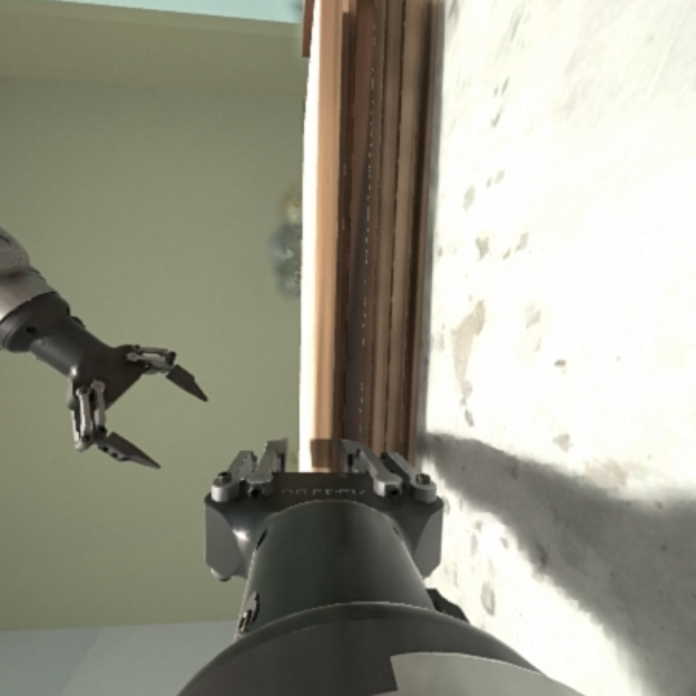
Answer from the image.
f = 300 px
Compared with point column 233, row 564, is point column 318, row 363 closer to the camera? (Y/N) N.
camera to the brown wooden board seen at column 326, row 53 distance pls Roughly 21.0 cm from the viewpoint.
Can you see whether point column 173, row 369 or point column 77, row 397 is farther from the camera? Point column 173, row 369, it's more distant.
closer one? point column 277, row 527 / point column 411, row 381 Closer: point column 277, row 527
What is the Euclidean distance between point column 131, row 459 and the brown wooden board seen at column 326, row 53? Looks like 36.5 cm.
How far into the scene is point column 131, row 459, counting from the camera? Maybe 26.5 cm.
